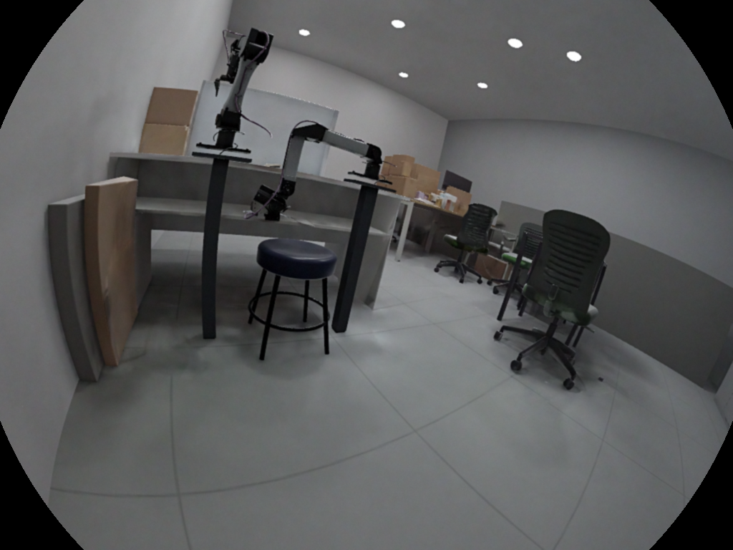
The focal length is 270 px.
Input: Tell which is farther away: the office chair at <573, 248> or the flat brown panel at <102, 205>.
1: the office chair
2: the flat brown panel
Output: 1: the office chair
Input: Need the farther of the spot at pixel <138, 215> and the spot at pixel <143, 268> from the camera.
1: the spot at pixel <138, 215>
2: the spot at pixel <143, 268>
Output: 2: the spot at pixel <143, 268>
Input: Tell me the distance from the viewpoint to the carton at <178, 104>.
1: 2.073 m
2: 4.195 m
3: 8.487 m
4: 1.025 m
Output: 4: 1.025 m
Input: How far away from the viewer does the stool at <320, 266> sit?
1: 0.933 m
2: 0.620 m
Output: 1: 0.933 m
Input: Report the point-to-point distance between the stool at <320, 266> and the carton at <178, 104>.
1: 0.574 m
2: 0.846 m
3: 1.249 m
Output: 3: 1.249 m
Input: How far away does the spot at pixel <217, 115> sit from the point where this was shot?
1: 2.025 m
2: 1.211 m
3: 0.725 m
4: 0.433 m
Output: 3: 0.725 m
